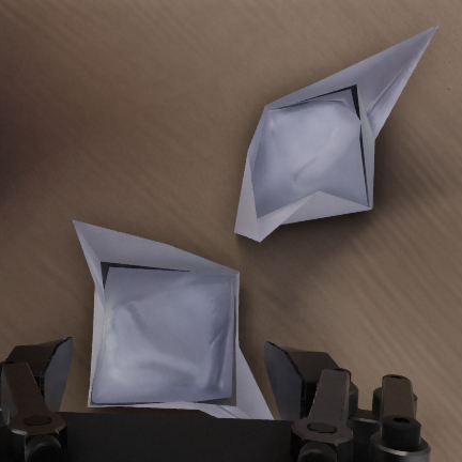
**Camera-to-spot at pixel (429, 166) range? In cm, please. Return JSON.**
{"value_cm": 25.7}

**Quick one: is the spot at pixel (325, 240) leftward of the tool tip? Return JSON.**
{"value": false}

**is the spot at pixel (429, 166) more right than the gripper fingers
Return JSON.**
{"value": true}

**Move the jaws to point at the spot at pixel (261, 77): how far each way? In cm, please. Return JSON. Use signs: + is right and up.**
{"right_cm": 3.7, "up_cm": 9.7}

